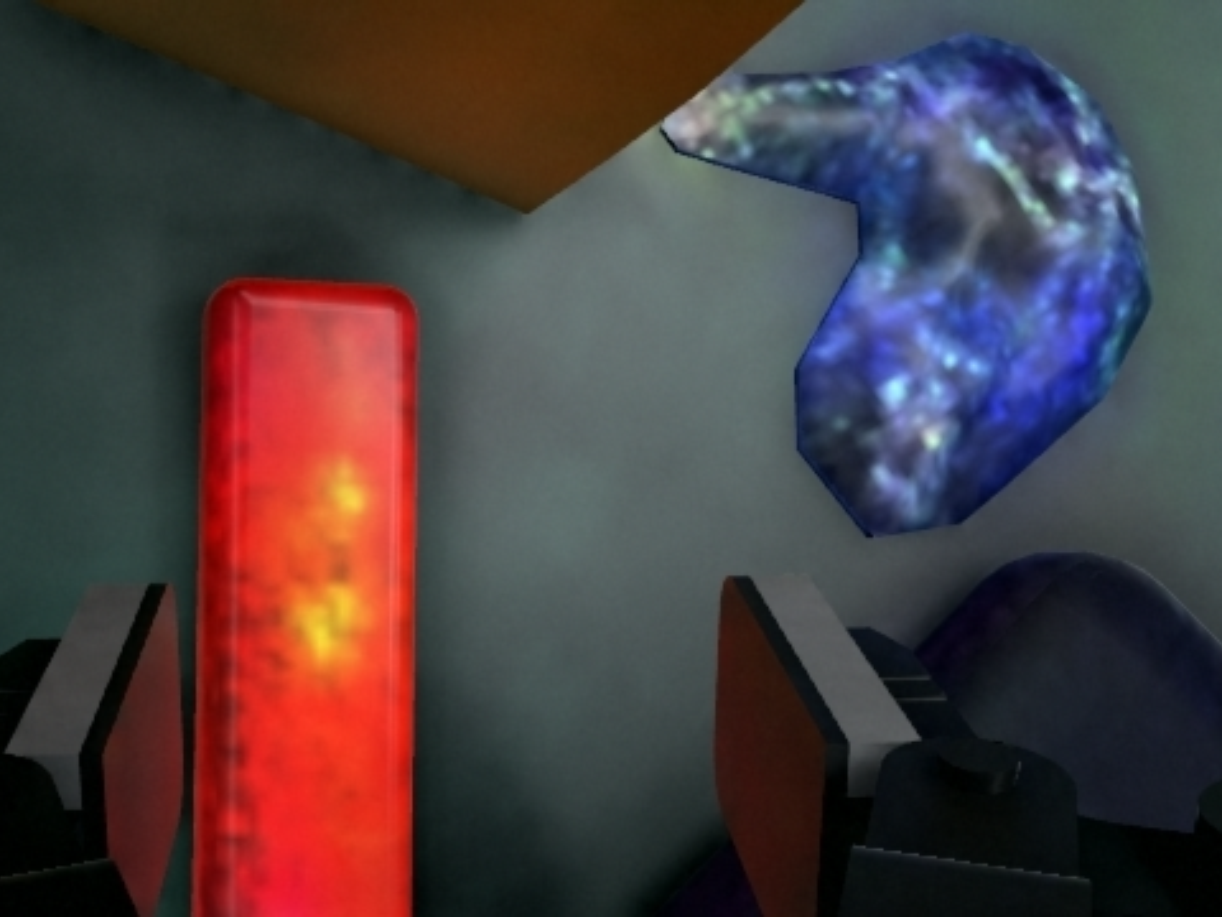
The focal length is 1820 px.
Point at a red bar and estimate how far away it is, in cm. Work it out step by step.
Location: (316, 602)
Opposite edges: (199, 596), (414, 599)
Span in the image = sqrt((414 - 199)**2 + (599 - 596)**2) = 215 px
Actual span ~ 2.5 cm
Distance = focal length * actual span / span in the image = 1820 * 2.5 / 215 = 21.2 cm
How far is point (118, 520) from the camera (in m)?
0.212
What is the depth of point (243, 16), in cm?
18.7
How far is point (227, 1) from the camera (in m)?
0.184
